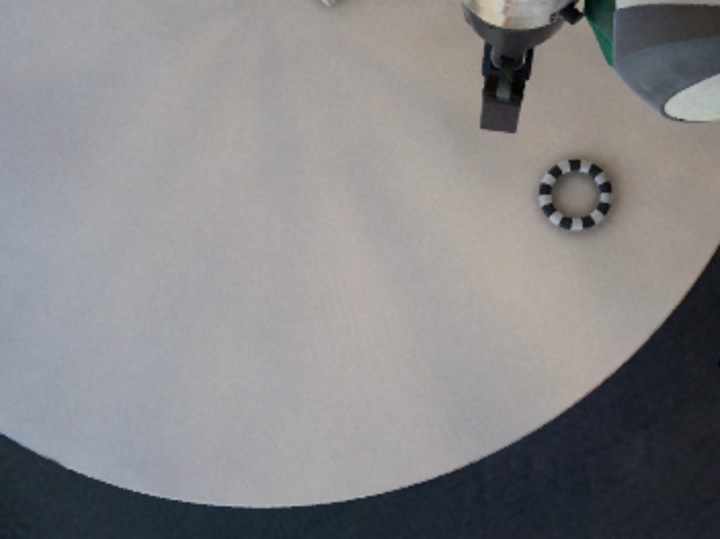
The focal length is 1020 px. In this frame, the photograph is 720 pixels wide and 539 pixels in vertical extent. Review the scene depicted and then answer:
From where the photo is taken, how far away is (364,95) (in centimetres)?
90.0

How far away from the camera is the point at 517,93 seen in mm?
693

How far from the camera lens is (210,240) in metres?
0.899

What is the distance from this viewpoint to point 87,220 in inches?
36.07

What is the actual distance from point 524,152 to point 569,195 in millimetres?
54

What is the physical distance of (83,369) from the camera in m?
0.897

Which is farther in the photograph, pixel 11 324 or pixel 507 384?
pixel 11 324

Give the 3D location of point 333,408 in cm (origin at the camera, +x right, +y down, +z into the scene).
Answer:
(-2.3, 11.9, 86.5)

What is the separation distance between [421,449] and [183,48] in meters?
0.420

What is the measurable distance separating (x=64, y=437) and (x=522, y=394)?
398 mm

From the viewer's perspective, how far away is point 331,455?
860 millimetres

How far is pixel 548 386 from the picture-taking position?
846mm

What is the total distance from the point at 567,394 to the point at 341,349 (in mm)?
193

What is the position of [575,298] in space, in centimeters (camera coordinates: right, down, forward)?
(18.1, 2.4, 85.3)

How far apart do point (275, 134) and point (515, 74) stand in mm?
256

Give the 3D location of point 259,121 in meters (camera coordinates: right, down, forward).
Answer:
(-0.090, -0.132, 0.909)

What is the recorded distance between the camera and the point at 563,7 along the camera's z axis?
61.0 cm

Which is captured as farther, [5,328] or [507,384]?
[5,328]

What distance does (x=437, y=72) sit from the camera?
895mm

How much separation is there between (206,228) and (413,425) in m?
0.251
